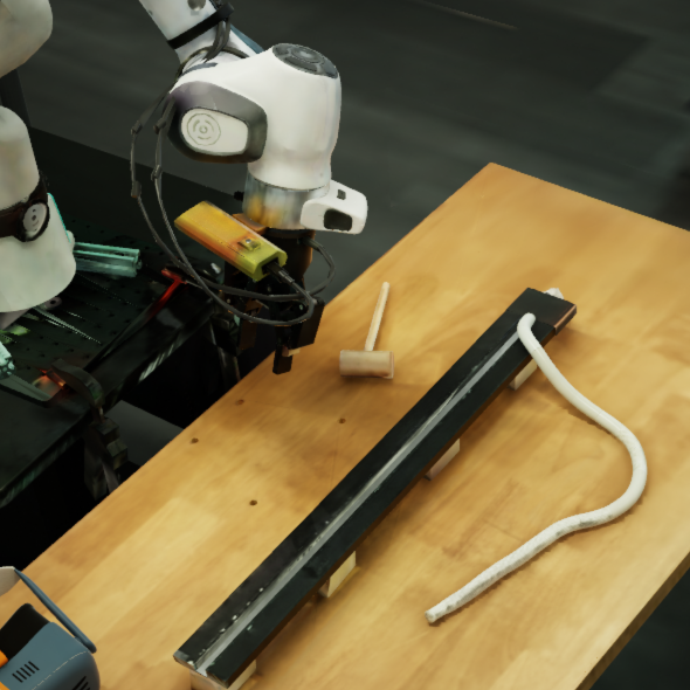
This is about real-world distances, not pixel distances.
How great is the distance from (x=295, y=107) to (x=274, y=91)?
2.6cm

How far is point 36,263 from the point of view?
2242 mm

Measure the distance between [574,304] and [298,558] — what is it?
0.499 meters

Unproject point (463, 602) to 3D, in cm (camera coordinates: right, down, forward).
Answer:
(12.4, 27.0, 192.0)

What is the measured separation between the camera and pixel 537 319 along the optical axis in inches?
85.86

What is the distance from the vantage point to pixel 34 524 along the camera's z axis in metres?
2.845

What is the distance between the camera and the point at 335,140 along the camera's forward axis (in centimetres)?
189.2

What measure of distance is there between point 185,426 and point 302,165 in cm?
68.1

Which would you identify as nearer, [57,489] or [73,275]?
[73,275]

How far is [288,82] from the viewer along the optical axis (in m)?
1.839

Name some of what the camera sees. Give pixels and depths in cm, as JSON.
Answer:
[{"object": "wooden mallet", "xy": [360, 368], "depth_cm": 220.3}, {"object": "long black beam", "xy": [243, 639], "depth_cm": 184.9}, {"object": "white rope", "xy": [518, 559], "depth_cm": 195.0}]

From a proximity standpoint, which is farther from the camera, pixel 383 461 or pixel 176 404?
pixel 176 404

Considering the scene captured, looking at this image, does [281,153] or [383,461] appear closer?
[281,153]

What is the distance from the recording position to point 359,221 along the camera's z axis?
75.27 inches

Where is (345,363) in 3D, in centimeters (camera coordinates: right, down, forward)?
(0.1, 2.2, 220.5)

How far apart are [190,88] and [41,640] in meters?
0.573

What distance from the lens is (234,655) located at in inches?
72.21

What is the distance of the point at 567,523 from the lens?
1.979 meters
